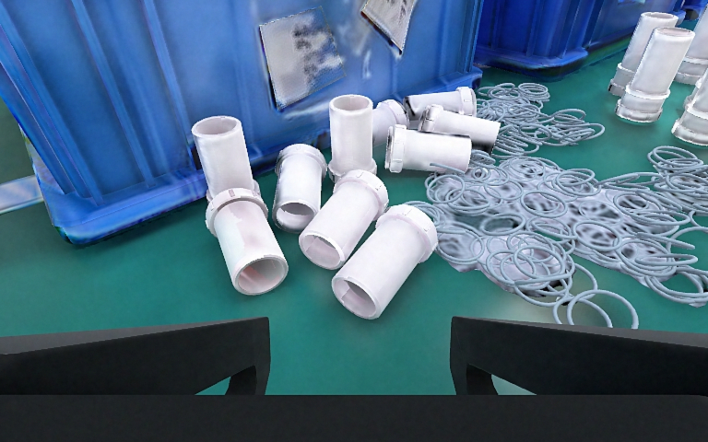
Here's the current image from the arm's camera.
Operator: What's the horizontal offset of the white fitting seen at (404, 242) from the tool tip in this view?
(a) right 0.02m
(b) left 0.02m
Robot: (a) right 0.02m
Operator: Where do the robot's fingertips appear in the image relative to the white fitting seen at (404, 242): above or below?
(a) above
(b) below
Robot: (b) below
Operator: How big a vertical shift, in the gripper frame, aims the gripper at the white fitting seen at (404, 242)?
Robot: up 0.01m
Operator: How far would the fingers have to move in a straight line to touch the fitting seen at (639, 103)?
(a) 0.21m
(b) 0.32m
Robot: (b) 0.32m
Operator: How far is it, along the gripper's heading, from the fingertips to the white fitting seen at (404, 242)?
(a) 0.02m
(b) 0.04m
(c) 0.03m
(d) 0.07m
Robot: (d) 0.07m
